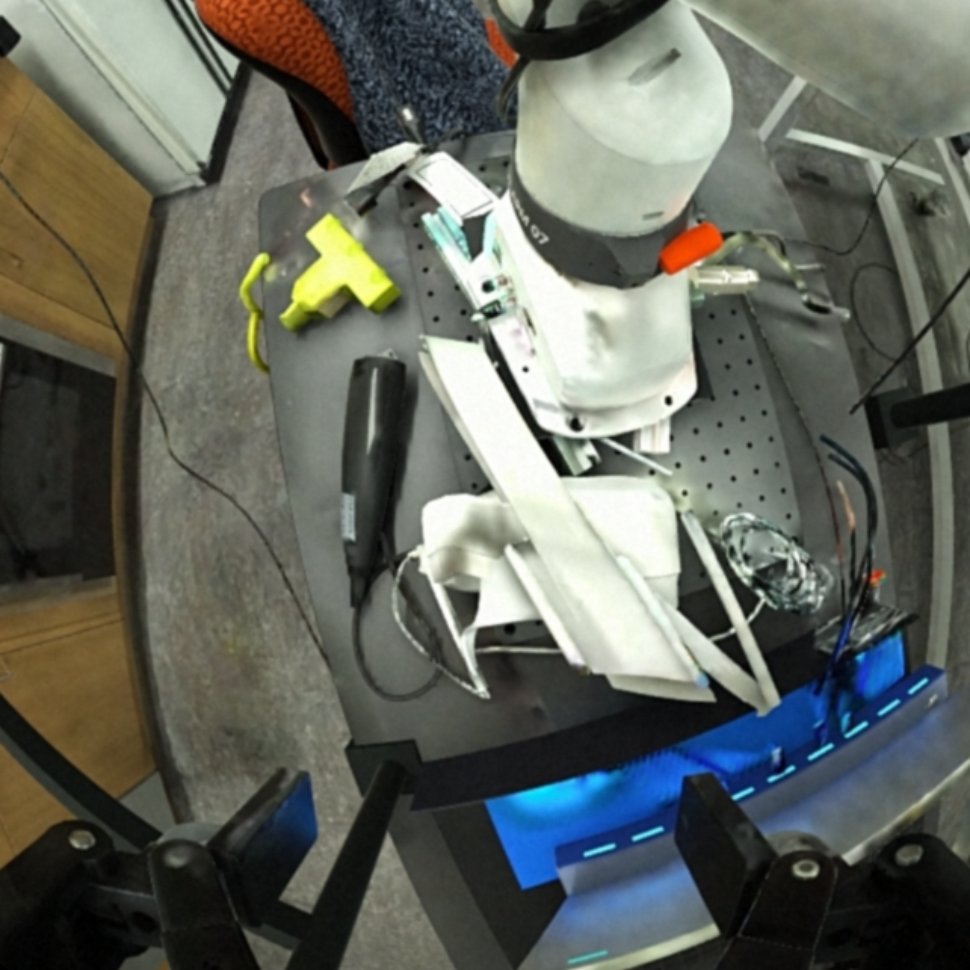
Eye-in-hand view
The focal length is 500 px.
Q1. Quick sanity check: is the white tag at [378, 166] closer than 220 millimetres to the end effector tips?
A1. no

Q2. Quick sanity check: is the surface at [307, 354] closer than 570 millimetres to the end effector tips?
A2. yes

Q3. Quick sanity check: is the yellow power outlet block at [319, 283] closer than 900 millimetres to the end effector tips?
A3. yes

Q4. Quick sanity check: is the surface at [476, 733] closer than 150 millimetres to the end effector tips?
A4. no

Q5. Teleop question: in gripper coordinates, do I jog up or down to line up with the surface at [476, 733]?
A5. down

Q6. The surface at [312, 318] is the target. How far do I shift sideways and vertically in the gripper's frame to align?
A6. left 185 millimetres / up 247 millimetres

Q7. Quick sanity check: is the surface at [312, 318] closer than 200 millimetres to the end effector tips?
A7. no

